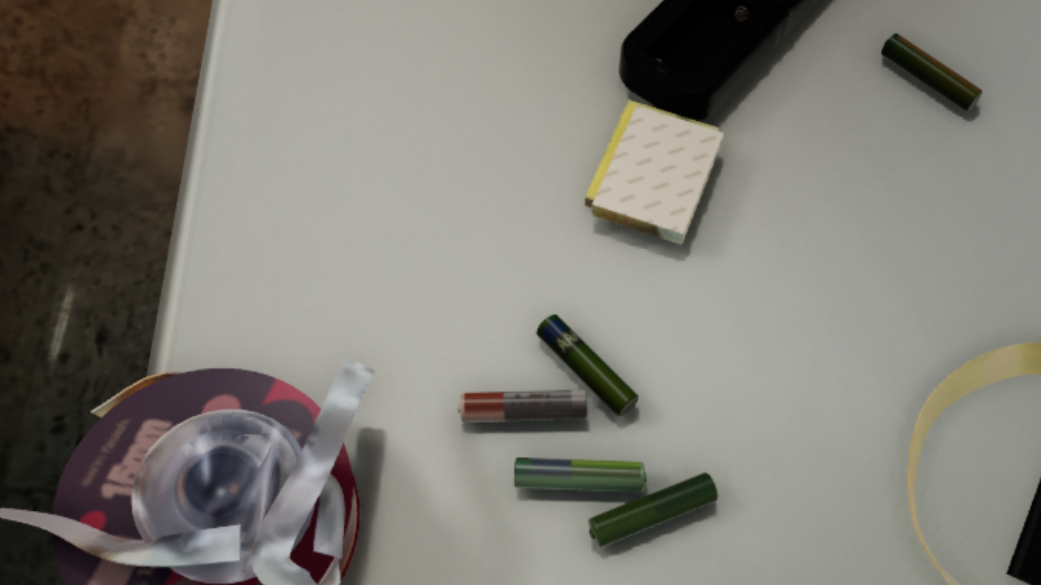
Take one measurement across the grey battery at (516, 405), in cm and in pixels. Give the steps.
Physical span ≈ 4.4 cm
Opposite edges: (457, 407), (586, 404)
Apparent span = √((586 − 457)² + (407 − 404)²) = 129 px
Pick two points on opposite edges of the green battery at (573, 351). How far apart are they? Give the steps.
Physical span ≈ 4.4 cm
Opposite edges: (543, 320), (630, 408)
Apparent span = √((630 − 543)² + (408 − 320)²) = 124 px
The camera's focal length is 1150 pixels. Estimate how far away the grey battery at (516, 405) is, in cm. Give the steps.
Distance = focal length × physical span / apparent span = 1150 × 4.4 / 129 = 39.2 cm
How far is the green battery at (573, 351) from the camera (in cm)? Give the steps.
Distance = focal length × physical span / apparent span = 1150 × 4.4 / 124 = 40.8 cm
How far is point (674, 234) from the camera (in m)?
0.42
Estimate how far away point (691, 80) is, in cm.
44.8
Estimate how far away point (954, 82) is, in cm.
46.2
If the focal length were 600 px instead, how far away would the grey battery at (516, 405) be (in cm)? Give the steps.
Distance = focal length × physical span / apparent span = 600 × 4.4 / 129 = 20.5 cm
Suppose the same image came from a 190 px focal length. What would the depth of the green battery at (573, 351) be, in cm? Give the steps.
Distance = focal length × physical span / apparent span = 190 × 4.4 / 124 = 6.7 cm
